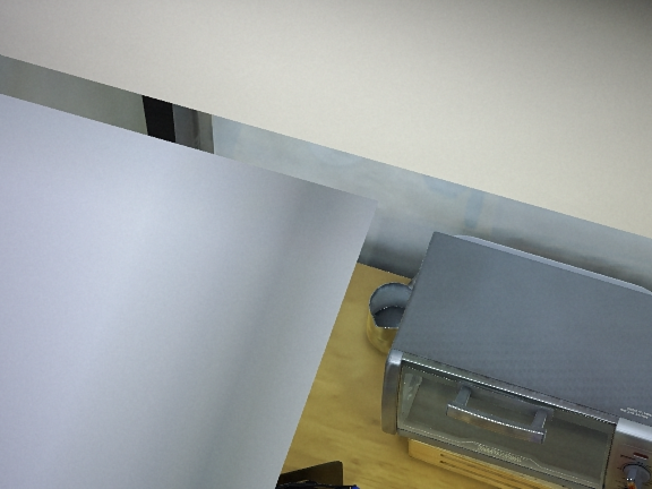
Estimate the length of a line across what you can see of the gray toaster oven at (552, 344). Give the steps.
Real span ≈ 28.4 cm
Edges: (514, 470), (576, 267)
Apparent span = √((576 − 514)² + (470 − 267)²) = 212 px
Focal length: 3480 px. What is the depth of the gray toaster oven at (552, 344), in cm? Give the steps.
Distance from the camera = focal length × real span ÷ apparent span = 3480 × 28.4 ÷ 212 = 466.2 cm
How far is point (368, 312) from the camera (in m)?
4.774
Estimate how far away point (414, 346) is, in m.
4.487
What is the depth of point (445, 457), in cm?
463.9
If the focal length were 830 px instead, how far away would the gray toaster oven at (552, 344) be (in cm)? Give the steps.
Distance from the camera = focal length × real span ÷ apparent span = 830 × 28.4 ÷ 212 = 111.2 cm
